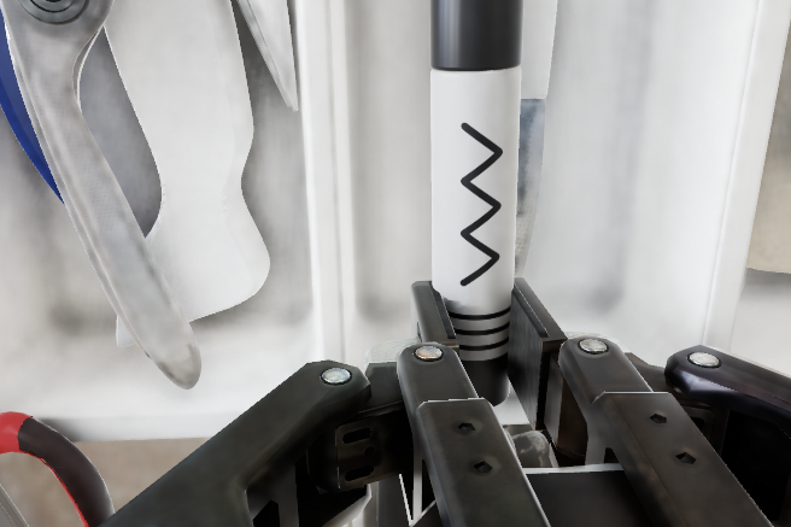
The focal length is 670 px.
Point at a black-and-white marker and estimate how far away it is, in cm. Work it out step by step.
Position in the image: (473, 140)
Edge pixels: (431, 236), (516, 236)
Apparent size = 516 - 431 = 85 px
Real size ~ 1.9 cm
Depth = focal length * real size / apparent size = 670 * 1.9 / 85 = 15.0 cm
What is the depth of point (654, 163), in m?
0.18
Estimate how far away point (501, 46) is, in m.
0.14
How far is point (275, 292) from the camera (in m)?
0.21
